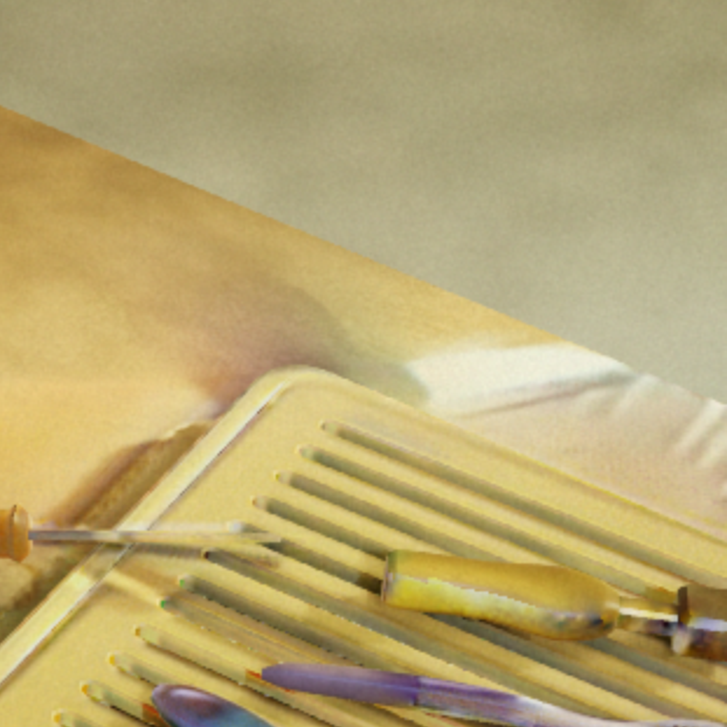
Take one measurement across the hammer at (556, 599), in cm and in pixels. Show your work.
Actual size ≈ 3.1 cm
Edge pixels: (551, 640), (561, 565)
Size in pixels = sqrt((561 - 551)^2 + (640 - 565)^2) = 76 px
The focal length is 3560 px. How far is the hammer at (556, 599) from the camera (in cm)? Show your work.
Depth = focal length * actual size / size in pixels = 3560 * 3.1 / 76 = 145.2 cm
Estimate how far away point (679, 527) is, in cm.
146.1
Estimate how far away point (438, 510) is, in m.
1.47
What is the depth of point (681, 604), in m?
1.39
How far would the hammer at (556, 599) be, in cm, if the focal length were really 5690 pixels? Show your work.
Depth = focal length * actual size / size in pixels = 5690 * 3.1 / 76 = 232.1 cm
